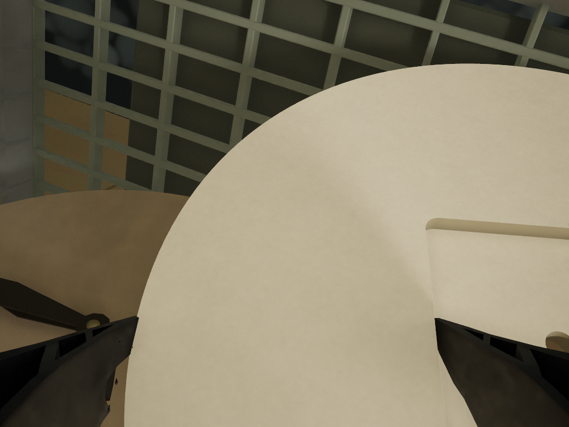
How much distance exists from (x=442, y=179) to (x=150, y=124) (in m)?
0.169

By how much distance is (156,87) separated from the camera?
24.7 centimetres

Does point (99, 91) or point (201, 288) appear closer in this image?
point (201, 288)

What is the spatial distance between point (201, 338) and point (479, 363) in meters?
0.060

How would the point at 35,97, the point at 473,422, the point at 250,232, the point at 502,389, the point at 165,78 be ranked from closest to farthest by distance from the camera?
the point at 502,389
the point at 473,422
the point at 250,232
the point at 165,78
the point at 35,97

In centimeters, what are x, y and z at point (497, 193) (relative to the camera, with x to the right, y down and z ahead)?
(6.1, -0.6, 13.8)

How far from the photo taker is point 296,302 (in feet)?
0.384

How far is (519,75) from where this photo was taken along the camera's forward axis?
0.170m

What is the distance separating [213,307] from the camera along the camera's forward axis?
0.116 m

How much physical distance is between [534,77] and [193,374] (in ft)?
0.497

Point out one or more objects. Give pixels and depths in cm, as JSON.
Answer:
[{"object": "grey plastic crate", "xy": [28, 41], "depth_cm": 25.8}]

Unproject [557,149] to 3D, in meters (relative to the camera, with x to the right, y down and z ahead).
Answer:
(0.085, -0.020, 0.149)

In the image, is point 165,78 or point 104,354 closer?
point 104,354

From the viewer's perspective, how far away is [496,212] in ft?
0.440

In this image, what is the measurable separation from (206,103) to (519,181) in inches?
6.12

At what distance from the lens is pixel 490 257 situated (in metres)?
0.132

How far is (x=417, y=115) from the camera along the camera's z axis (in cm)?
15.7

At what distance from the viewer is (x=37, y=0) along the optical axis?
0.251 meters
